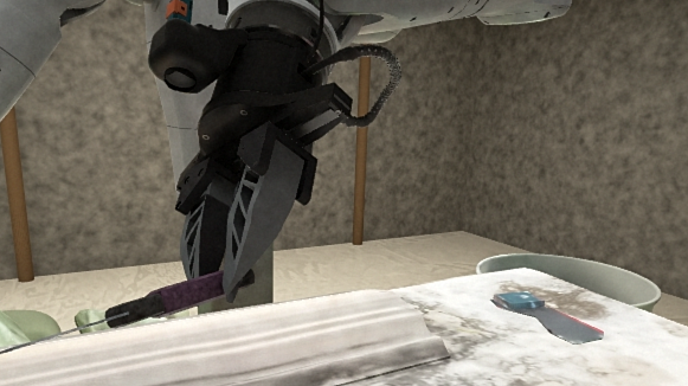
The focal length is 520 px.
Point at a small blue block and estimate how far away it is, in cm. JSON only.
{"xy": [518, 302], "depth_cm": 54.3}
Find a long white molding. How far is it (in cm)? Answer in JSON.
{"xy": [224, 378], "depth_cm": 36.9}
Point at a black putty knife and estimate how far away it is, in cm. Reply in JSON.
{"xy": [197, 291], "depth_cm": 26.0}
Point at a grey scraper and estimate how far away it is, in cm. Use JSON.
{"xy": [580, 329], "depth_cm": 49.7}
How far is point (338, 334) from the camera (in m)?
0.422
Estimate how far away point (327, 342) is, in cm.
41.5
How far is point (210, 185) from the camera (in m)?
0.319
